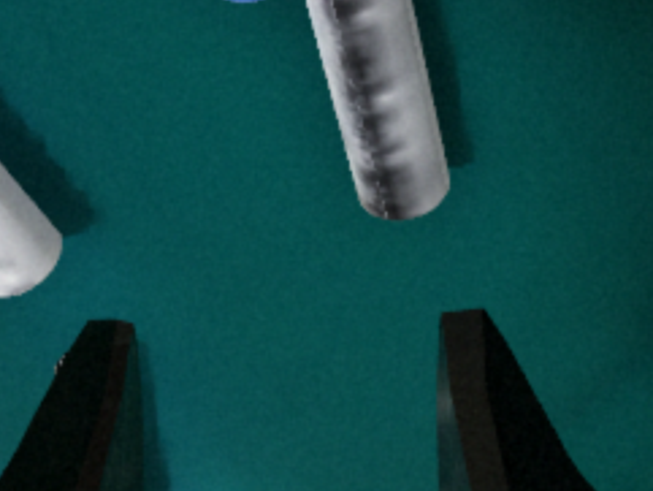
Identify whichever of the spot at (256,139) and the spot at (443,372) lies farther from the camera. the spot at (256,139)
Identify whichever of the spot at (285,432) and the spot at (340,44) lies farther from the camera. the spot at (285,432)
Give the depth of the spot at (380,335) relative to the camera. 28.3 cm
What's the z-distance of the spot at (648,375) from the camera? 28.8 cm
